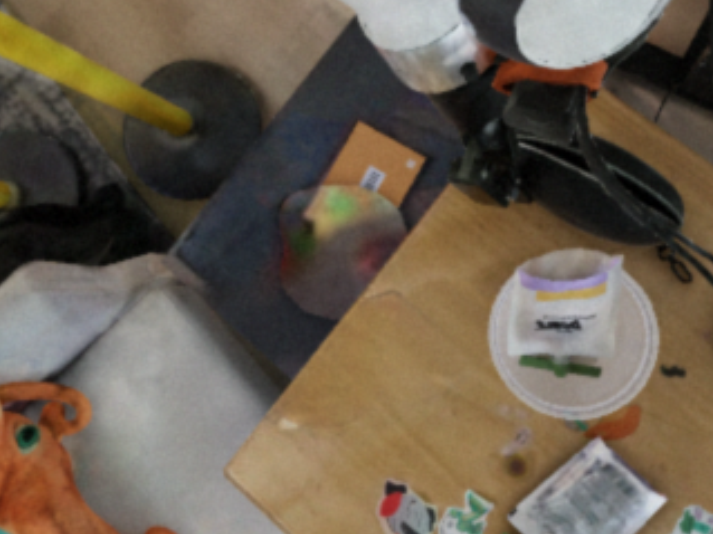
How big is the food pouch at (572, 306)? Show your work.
Physical span ~ 7.4 cm
Endpoints: (512, 300), (616, 311)
Span in the image = sqrt((616 - 512)**2 + (311 - 300)**2) = 105 px
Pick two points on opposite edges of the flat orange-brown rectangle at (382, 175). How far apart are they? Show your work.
Physical span ~ 13.7 cm
Endpoints: (340, 152), (407, 189)
Span in the image = sqrt((407 - 340)**2 + (189 - 152)**2) = 77 px
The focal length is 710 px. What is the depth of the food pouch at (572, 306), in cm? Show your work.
Distance = focal length * physical span / span in the image = 710 * 7.4 / 105 = 50.0 cm
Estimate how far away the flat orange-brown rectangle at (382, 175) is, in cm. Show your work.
Distance = focal length * physical span / span in the image = 710 * 13.7 / 77 = 126.3 cm
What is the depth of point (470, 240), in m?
0.657
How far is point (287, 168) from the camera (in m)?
1.258
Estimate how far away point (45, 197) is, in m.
1.728
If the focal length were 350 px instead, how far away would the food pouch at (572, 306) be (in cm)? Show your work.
Distance = focal length * physical span / span in the image = 350 * 7.4 / 105 = 24.7 cm
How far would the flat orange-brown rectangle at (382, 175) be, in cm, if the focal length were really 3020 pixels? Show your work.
Distance = focal length * physical span / span in the image = 3020 * 13.7 / 77 = 537.3 cm
